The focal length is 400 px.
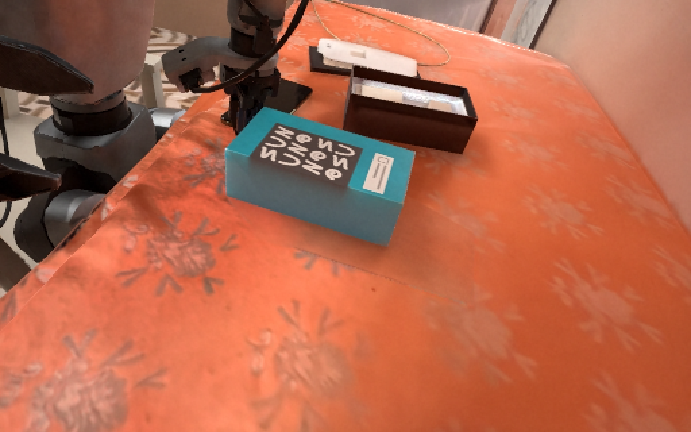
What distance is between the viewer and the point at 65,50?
395 mm

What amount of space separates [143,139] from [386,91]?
36.0 cm

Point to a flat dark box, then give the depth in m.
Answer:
(315, 61), 0.720 m

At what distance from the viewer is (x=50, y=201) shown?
19.42 inches

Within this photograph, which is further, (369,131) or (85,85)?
(369,131)

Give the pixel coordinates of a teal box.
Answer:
(289,165)

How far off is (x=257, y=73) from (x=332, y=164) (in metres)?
0.130

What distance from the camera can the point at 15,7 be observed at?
36.0cm

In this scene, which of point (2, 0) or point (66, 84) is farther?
point (2, 0)

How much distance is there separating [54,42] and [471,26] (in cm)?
206.0

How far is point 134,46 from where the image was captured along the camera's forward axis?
48.5 cm

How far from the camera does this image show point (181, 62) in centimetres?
41.2

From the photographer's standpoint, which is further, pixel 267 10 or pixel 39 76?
pixel 267 10

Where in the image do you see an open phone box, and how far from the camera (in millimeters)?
(402, 118), 564 millimeters

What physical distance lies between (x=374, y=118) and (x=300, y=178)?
0.687 feet

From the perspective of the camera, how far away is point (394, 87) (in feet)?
2.059

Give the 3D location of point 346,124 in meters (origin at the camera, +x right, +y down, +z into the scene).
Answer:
(0.001, -0.130, 0.575)

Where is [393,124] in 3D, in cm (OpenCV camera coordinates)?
(6.8, -12.9, 57.2)

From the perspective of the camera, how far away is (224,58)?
0.417 metres

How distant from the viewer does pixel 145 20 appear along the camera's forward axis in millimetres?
485
